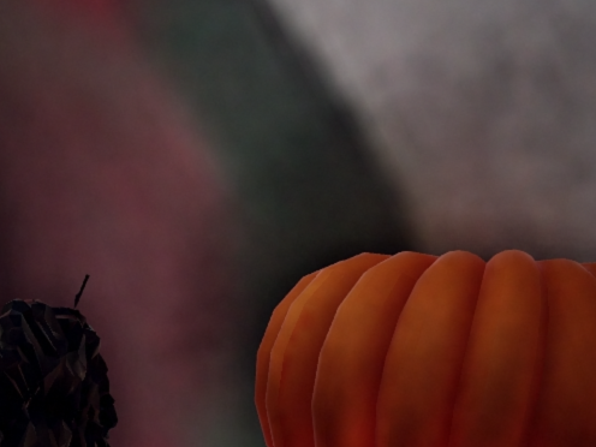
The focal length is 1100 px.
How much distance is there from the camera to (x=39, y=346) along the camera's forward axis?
6.9 cm

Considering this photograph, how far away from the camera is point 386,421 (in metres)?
0.068

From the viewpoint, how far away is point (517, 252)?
7.2cm

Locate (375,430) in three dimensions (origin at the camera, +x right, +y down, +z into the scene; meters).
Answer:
(0.005, 0.013, 0.070)

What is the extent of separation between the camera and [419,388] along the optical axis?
6.7cm

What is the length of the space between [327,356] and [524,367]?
1.3 centimetres

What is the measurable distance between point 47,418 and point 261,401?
0.052ft

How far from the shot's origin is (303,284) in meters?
0.080

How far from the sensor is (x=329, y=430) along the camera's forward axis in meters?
0.070

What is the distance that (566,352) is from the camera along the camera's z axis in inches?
2.66

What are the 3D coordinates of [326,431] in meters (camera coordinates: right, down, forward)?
(0.002, 0.013, 0.071)

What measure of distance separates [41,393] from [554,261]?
1.34 inches

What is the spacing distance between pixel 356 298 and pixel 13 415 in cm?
2.3

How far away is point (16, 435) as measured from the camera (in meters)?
0.063

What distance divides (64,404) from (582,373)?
34 mm

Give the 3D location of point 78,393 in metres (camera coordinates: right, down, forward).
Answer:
(-0.015, 0.012, 0.075)

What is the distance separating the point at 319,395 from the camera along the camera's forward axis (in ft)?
0.233

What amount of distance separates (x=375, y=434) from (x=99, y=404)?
24 mm
